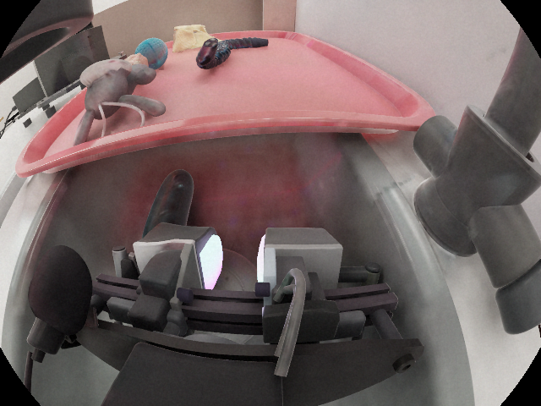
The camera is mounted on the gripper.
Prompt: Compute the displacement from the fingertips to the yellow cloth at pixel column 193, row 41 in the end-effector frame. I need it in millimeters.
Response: left: 111, up: 231 and forward: 219

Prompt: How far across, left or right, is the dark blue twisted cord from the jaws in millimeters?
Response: left: 28

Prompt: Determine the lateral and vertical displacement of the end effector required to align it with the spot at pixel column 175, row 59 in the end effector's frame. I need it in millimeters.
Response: left: 113 and up: 173

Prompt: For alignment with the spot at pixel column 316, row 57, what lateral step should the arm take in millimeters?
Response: right: 68

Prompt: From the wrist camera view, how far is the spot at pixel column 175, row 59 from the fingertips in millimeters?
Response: 263

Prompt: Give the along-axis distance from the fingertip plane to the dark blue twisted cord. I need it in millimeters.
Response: 52

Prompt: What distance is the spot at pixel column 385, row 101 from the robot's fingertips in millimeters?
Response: 141

